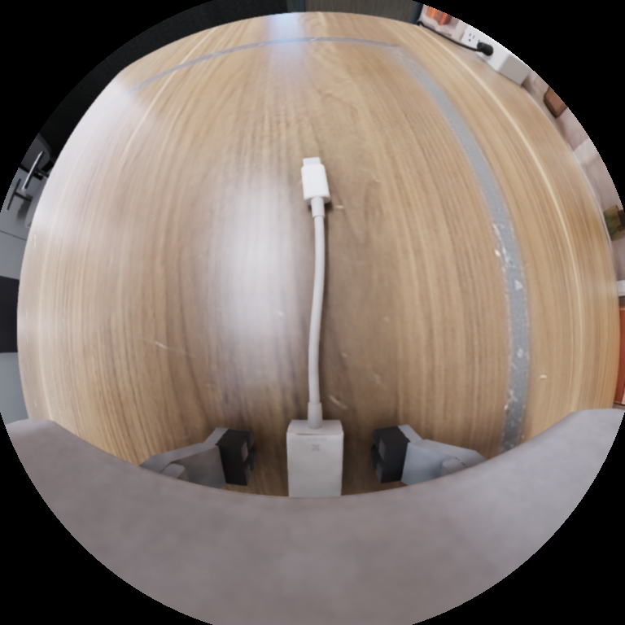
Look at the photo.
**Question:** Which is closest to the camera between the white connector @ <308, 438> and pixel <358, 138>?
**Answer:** the white connector @ <308, 438>

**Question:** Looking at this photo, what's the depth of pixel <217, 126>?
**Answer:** 3.8 in

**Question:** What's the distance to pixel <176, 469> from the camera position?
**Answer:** 1.7 in

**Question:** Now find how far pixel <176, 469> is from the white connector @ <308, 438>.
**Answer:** 1.8 in

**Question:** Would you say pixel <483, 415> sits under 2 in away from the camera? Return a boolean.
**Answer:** false

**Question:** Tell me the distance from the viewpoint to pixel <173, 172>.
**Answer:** 3.7 in

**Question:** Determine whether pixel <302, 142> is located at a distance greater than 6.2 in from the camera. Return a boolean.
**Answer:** false

